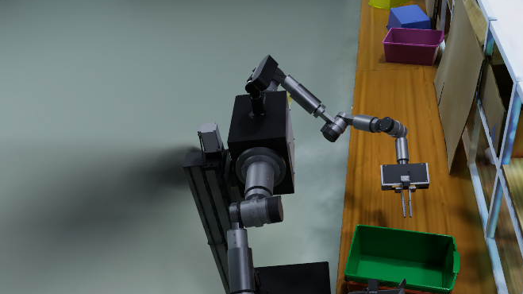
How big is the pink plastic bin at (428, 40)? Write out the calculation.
True size ≈ 31.5 cm
Opposite edges: (383, 44), (437, 48)
Apparent size = √((437 - 383)² + (48 - 44)²) = 54 px
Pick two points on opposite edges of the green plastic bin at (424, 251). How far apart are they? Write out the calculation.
True size ≈ 34.6 cm
Opposite edges: (349, 250), (459, 266)
Apparent size = √((459 - 349)² + (266 - 250)²) = 111 px
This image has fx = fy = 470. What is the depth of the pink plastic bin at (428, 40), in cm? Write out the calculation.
Distance from the camera = focal length × true size / apparent size = 470 × 31.5 / 54 = 274.2 cm
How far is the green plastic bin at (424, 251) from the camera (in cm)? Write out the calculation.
Distance from the camera = focal length × true size / apparent size = 470 × 34.6 / 111 = 146.5 cm
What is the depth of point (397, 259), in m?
1.649
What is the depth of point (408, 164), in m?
1.624
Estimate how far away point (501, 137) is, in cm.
146.4
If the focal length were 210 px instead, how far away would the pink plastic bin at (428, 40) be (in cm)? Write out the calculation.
Distance from the camera = focal length × true size / apparent size = 210 × 31.5 / 54 = 122.5 cm
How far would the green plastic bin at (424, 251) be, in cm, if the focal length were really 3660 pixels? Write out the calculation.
Distance from the camera = focal length × true size / apparent size = 3660 × 34.6 / 111 = 1140.9 cm
